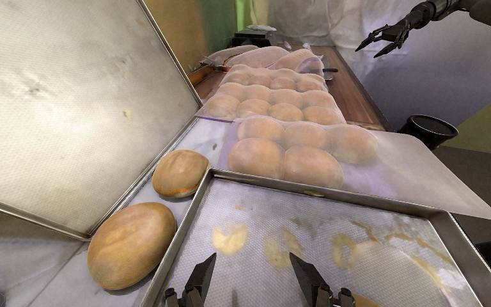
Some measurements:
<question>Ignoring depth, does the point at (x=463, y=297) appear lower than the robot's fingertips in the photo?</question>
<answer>yes</answer>
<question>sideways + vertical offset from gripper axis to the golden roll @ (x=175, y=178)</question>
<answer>143 mm left; 85 mm up</answer>
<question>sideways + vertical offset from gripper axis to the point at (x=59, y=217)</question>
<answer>289 mm left; 30 mm up</answer>
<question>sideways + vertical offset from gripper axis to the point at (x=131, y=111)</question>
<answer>263 mm left; 229 mm up</answer>
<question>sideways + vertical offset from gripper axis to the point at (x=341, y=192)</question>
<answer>179 mm right; 57 mm up</answer>
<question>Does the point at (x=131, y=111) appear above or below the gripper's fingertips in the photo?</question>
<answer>above</answer>
